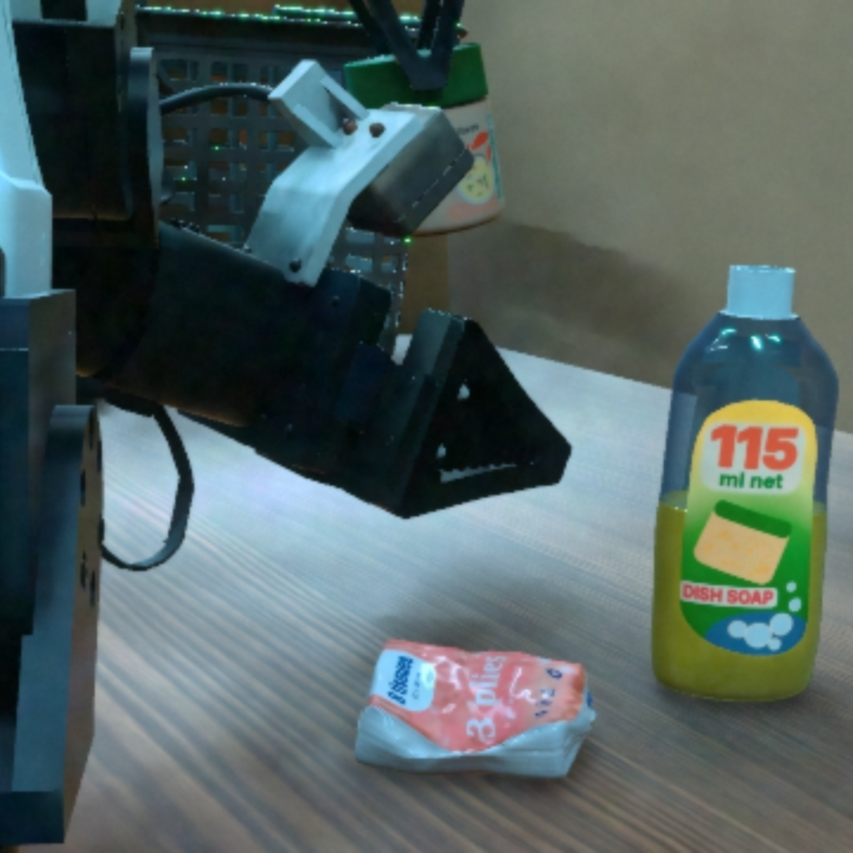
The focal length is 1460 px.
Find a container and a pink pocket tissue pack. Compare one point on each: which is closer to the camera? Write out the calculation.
Container: at (716, 496), depth: about 52.0 cm
Pink pocket tissue pack: at (539, 719), depth: about 45.7 cm
Depths: 45.7 < 52.0
Closer: pink pocket tissue pack
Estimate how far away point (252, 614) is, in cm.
61.0
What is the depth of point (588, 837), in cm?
42.9
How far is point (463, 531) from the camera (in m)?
0.752
